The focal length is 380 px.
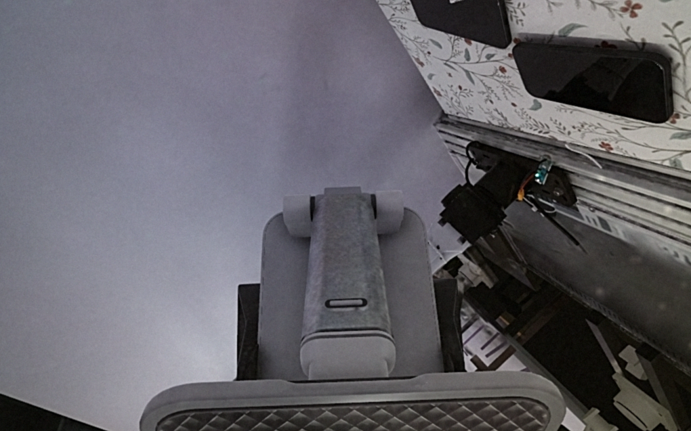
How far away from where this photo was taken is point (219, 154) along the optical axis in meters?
0.662

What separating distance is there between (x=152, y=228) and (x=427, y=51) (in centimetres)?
55.0

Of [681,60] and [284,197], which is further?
[681,60]

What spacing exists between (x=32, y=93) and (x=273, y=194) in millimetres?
385

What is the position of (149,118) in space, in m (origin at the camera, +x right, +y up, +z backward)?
(-0.313, 0.155, -0.603)

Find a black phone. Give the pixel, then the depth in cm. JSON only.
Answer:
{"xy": [616, 69], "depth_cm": 31.6}

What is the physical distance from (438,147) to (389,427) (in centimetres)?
80.5

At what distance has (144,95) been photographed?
1.930 feet

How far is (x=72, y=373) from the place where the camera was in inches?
28.42

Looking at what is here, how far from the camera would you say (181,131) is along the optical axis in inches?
24.68

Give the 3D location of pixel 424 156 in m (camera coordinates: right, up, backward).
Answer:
(0.170, 0.127, -0.814)

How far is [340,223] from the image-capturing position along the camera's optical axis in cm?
12.2

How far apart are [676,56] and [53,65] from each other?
714mm

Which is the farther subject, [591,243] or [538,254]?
[538,254]

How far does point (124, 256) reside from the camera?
2.206ft

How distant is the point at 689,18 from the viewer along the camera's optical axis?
0.833 ft

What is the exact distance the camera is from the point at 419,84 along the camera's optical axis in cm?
74.4

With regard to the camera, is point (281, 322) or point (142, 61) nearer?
point (281, 322)
